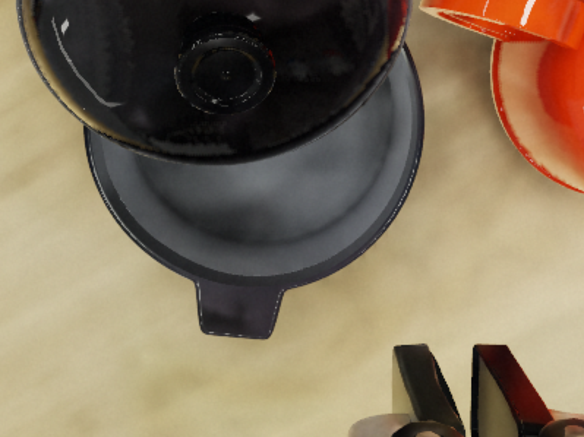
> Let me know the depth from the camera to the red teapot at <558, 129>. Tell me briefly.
I'd say 26.9 cm.
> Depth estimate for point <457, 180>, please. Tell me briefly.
That's 34.2 cm.
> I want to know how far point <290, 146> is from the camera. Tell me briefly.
Roughly 28.5 cm.
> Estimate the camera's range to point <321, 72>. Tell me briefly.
Looks like 26.0 cm.
